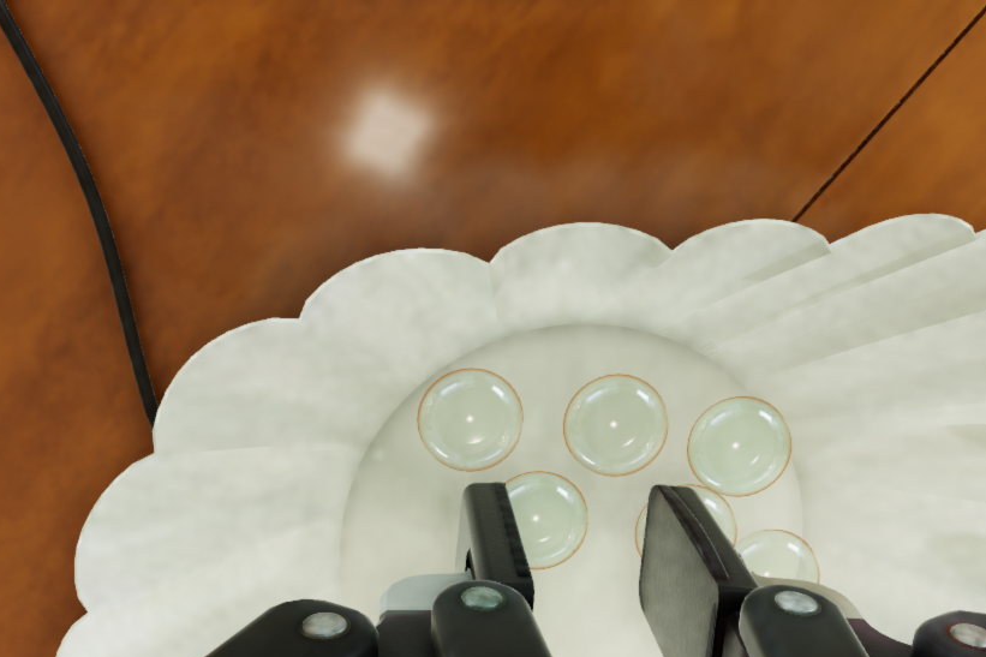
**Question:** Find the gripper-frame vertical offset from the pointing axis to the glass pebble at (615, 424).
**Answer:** Up: 16 millimetres.

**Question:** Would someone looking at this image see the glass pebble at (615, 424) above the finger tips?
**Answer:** Yes.

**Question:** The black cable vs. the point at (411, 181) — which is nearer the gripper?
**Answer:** The point at (411, 181).

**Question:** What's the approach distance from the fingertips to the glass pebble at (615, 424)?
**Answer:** About 9 millimetres.

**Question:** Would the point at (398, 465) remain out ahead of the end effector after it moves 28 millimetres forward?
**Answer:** No.

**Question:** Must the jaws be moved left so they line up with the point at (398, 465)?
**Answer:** Yes.

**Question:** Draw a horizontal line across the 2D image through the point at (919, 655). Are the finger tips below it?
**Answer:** No.

